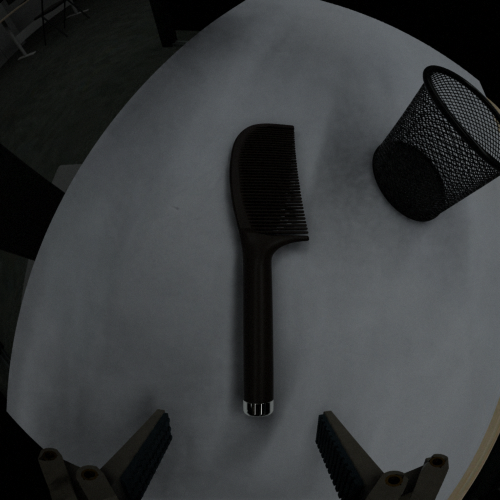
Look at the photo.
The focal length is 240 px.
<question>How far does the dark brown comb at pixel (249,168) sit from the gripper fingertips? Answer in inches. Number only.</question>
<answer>6.6</answer>
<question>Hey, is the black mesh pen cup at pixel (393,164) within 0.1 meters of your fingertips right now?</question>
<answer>nope</answer>
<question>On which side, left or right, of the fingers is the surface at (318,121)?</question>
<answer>right</answer>
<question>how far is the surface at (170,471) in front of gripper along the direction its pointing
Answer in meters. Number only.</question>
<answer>0.019</answer>
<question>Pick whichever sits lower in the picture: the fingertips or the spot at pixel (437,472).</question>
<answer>the spot at pixel (437,472)</answer>
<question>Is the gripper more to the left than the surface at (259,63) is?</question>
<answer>yep</answer>
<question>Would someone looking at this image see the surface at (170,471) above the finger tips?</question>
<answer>nope</answer>
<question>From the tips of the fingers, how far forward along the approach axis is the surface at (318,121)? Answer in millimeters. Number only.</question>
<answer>56</answer>
